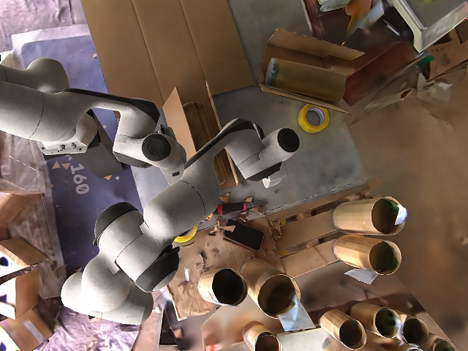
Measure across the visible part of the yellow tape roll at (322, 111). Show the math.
True span ≈ 12.8 cm
Edge pixels: (298, 115), (327, 123)
Span in pixels = √((327 − 298)² + (123 − 115)²) = 30 px
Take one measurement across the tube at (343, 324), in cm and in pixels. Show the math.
True span ≈ 11.0 cm
Edge pixels: (335, 337), (350, 315)
Span in pixels = √((350 − 335)² + (337 − 315)²) = 27 px
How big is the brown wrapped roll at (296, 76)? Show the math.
True span ≈ 33.2 cm
Edge pixels: (266, 70), (345, 88)
Span in pixels = √((345 − 266)² + (88 − 70)²) = 81 px
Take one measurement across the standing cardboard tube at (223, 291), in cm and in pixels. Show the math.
True span ≈ 12.1 cm
Edge pixels: (223, 268), (223, 305)
Span in pixels = 305 − 268 = 37 px
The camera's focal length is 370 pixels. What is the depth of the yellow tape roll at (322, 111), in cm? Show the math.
Distance from the camera = focal length × true span / span in pixels = 370 × 12.8 / 30 = 157.9 cm
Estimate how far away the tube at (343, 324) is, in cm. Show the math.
Distance from the camera = focal length × true span / span in pixels = 370 × 11.0 / 27 = 150.7 cm
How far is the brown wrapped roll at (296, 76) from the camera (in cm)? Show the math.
Distance from the camera = focal length × true span / span in pixels = 370 × 33.2 / 81 = 151.7 cm
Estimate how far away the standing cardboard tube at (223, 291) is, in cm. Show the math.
Distance from the camera = focal length × true span / span in pixels = 370 × 12.1 / 37 = 121.0 cm
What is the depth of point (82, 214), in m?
2.118
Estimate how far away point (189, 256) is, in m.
1.455
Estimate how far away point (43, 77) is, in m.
1.037
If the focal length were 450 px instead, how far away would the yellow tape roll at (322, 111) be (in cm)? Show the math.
Distance from the camera = focal length × true span / span in pixels = 450 × 12.8 / 30 = 192.0 cm
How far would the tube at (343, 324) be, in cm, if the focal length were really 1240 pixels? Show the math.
Distance from the camera = focal length × true span / span in pixels = 1240 × 11.0 / 27 = 505.2 cm
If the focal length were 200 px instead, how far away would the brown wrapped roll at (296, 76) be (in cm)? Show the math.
Distance from the camera = focal length × true span / span in pixels = 200 × 33.2 / 81 = 82.0 cm
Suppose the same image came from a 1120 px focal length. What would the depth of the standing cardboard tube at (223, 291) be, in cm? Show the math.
Distance from the camera = focal length × true span / span in pixels = 1120 × 12.1 / 37 = 366.3 cm
